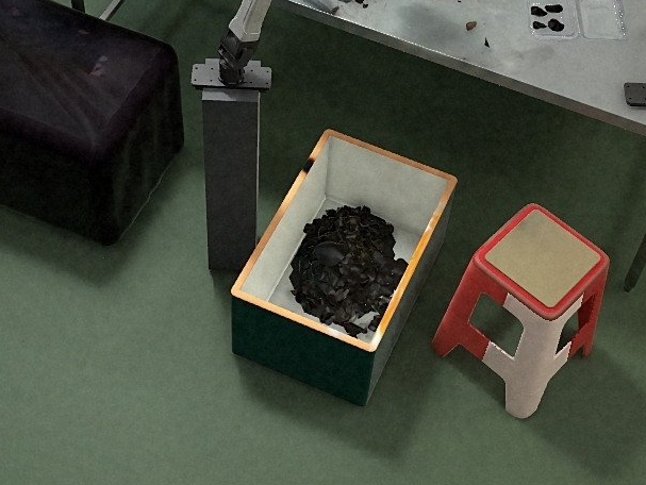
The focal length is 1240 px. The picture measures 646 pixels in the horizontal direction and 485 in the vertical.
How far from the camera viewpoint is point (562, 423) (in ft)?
11.536

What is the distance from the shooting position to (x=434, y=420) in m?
3.502

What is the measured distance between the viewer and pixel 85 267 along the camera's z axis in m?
3.728

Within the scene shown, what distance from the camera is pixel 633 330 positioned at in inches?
145.75

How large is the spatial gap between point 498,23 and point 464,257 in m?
0.815

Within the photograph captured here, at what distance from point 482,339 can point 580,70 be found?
30.65 inches

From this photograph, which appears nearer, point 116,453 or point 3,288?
point 116,453

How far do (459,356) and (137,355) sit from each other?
3.027 feet

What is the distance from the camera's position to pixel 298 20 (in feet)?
14.276

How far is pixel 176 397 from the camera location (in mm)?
3502

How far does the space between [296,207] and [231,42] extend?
2.314ft

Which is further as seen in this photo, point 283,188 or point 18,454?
point 283,188

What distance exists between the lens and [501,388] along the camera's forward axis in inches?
140.52

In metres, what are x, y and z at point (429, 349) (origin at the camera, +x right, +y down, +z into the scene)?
(0.309, 0.310, 3.630)

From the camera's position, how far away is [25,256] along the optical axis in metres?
3.738

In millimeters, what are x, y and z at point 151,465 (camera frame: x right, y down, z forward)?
(-459, 597, 3385)
